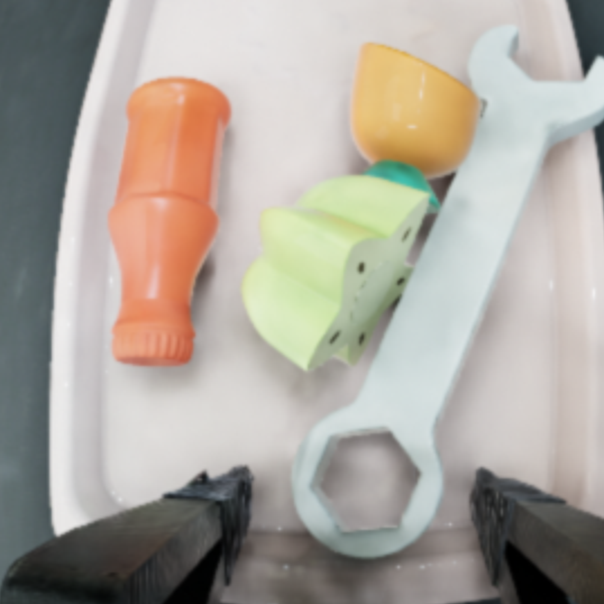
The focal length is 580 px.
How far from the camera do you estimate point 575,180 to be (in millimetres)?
153

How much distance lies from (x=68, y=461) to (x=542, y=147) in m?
0.151

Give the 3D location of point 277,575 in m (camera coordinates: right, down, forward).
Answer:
(-0.007, 0.066, 0.131)

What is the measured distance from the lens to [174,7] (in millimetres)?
188

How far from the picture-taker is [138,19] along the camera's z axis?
0.182 m

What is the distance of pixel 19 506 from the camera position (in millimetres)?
152

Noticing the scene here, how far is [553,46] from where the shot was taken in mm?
166

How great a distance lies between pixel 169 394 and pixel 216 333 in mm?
21

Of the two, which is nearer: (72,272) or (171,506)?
(171,506)

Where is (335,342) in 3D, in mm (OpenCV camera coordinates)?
(8, 9, 130)

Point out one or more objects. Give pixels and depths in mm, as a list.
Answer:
- grey toy wrench [528, 115]: 150 mm
- toy bottle [180, 142]: 143 mm
- green toy food [313, 257]: 117 mm
- orange toy [429, 117]: 135 mm

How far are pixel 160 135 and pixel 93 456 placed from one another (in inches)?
3.40

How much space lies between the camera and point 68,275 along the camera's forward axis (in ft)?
0.502

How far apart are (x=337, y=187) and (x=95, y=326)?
0.249 ft

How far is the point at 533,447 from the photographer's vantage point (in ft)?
0.475

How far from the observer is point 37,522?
150mm
